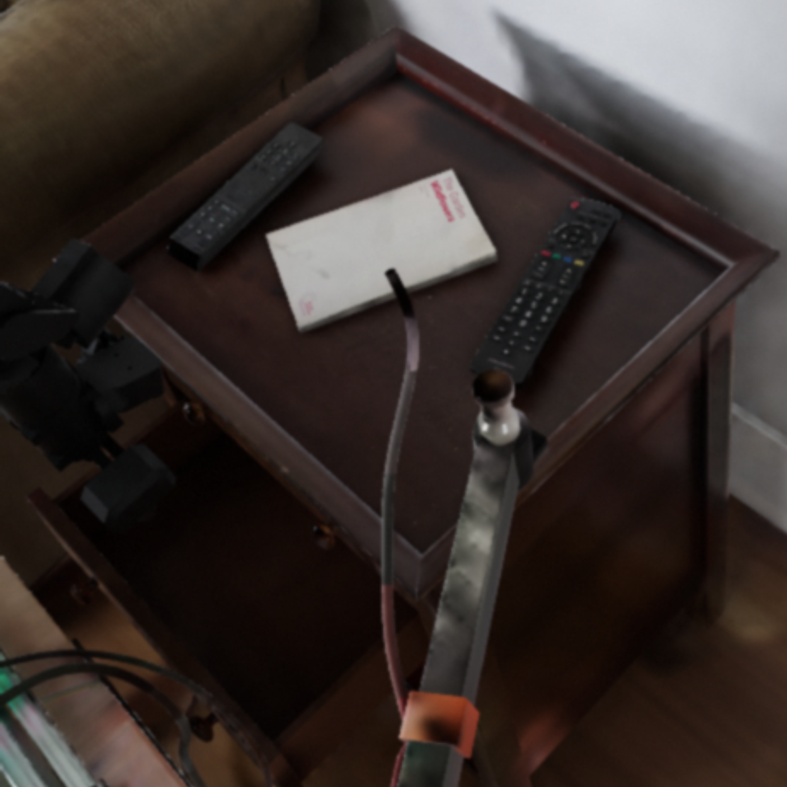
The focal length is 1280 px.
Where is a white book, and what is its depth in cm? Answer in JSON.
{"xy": [375, 235], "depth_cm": 118.5}
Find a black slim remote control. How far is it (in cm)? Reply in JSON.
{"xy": [201, 244], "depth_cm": 118.3}
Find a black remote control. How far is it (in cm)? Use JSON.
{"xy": [578, 220], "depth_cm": 115.2}
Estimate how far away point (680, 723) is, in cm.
152.4
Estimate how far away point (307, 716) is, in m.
1.053
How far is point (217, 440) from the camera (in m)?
1.335
